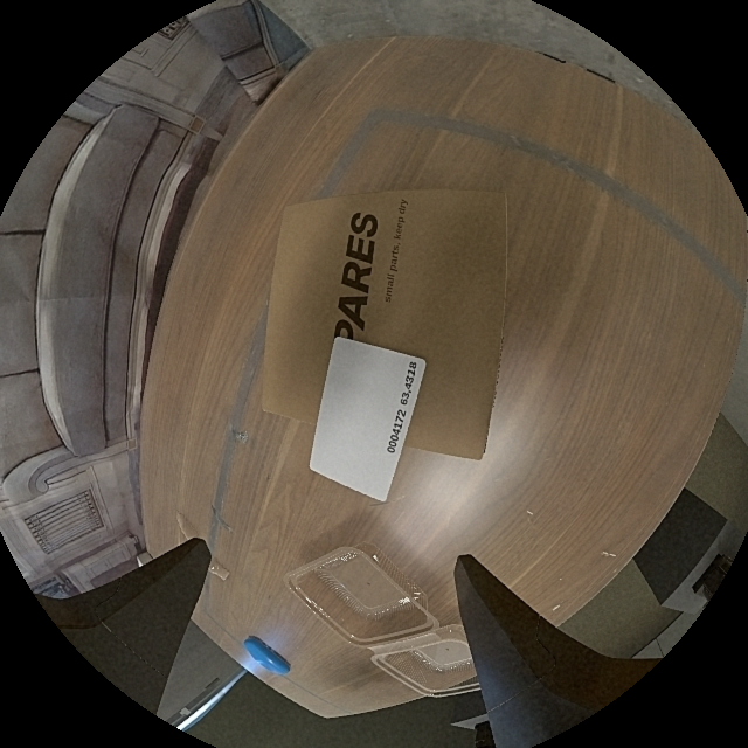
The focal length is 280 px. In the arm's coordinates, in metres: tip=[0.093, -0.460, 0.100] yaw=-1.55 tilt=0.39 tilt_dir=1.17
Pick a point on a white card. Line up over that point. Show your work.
White card: at (374, 431)
Going straight down, the gripper lands at: (423, 438)
Error right in the picture ≈ -0.011 m
Error up in the picture ≈ 0.027 m
Picture right, in the arm's axes = (cos(yaw), sin(yaw)) = (cos(-1.55), sin(-1.55)) = (0.021, -1.000)
Picture up, in the arm's axes = (-sin(yaw), cos(yaw)) = (1.000, 0.021)
Move = error right · picture right + error up · picture up = -0.011 · (0.021, -1.000) + 0.027 · (1.000, 0.021) = (0.027, 0.012) m
New position = tip + move = (0.093, -0.460) + (0.027, 0.012) = (0.120, -0.448) m
Distance to move = √(0.027² + 0.012²) = 0.030 m
Lined up already (within 0.02 m)? 0.030 ≥ 0.02, so no
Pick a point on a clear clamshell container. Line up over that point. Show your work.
Clear clamshell container: at (345, 573)
Going straight down, the gripper lands at: (423, 438)
Error right in the picture ≈ -0.080 m
Error up in the picture ≈ -0.177 m
Picture right, in the arm's axes = (cos(yaw), sin(yaw)) = (cos(-1.55), sin(-1.55)) = (0.021, -1.000)
Picture up, in the arm's axes = (-sin(yaw), cos(yaw)) = (1.000, 0.021)
Move = error right · picture right + error up · picture up = -0.080 · (0.021, -1.000) + (-0.177) · (1.000, 0.021) = (-0.179, 0.076) m
New position = tip + move = (0.093, -0.460) + (-0.179, 0.076) = (-0.086, -0.384) m
Distance to move = √((-0.179)² + 0.076²) = 0.194 m
Lined up already (within 0.02 m)? 0.194 ≥ 0.02, so no
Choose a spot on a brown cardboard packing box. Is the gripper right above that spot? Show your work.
Brown cardboard packing box: at (390, 269)
Going straight down, the gripper lands at: (423, 438)
Error right in the picture ≈ -0.003 m
Error up in the picture ≈ 0.117 m
Picture right, in the arm's axes = (cos(yaw), sin(yaw)) = (cos(-1.55), sin(-1.55)) = (0.021, -1.000)
Picture up, in the arm's axes = (-sin(yaw), cos(yaw)) = (1.000, 0.021)
Move = error right · picture right + error up · picture up = -0.003 · (0.021, -1.000) + 0.117 · (1.000, 0.021) = (0.117, 0.005) m
New position = tip + move = (0.093, -0.460) + (0.117, 0.005) = (0.210, -0.455) m
Distance to move = √(0.117² + 0.005²) = 0.117 m
Lined up (within 0.02 m)? 0.117 ≥ 0.02, so no
